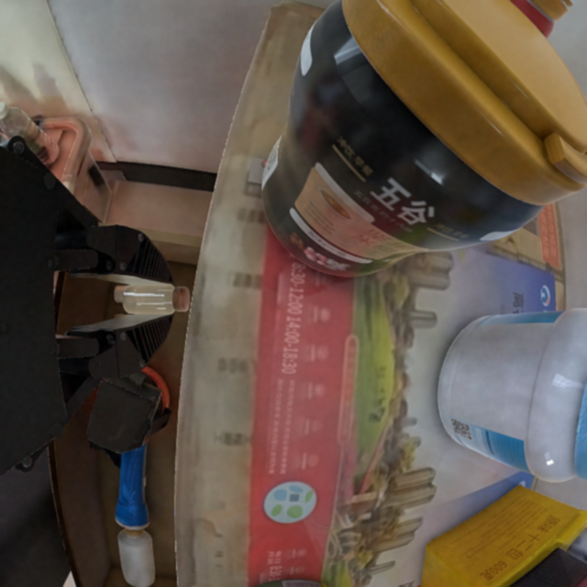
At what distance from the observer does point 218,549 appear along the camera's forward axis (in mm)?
196

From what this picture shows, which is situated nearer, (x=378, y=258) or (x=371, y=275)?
(x=378, y=258)

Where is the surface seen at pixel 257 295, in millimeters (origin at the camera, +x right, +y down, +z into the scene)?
(-27, 2, 227)

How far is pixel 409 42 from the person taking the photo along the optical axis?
0.06 m

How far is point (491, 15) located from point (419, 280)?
0.756ft

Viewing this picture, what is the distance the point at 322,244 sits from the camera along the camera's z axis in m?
0.18

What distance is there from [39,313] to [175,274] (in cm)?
31.1

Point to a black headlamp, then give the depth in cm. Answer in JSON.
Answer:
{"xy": [137, 414], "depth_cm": 25.3}

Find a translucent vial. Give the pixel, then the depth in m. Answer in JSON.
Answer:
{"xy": [133, 302], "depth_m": 0.166}

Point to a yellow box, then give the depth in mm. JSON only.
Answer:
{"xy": [521, 532], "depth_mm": 197}

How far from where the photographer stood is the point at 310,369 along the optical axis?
23.2cm

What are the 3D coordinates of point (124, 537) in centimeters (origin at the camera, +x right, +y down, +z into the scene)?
(-22.9, 33.1, 26.9)

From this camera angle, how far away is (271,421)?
0.22 m

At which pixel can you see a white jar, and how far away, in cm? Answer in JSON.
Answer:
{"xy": [523, 401], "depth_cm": 15.7}

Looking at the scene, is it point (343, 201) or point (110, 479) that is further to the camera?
point (110, 479)

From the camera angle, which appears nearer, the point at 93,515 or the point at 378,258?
the point at 378,258

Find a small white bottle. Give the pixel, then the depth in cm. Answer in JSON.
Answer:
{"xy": [132, 559], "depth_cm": 25.5}

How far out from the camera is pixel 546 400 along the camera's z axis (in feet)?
0.45

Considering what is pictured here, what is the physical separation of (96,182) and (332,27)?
0.84 metres

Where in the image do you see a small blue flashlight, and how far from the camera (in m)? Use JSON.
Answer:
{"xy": [130, 494], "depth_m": 0.283}

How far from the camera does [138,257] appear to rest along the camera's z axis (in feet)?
0.46

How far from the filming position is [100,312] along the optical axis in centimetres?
31.9

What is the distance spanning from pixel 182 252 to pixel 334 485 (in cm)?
27.3
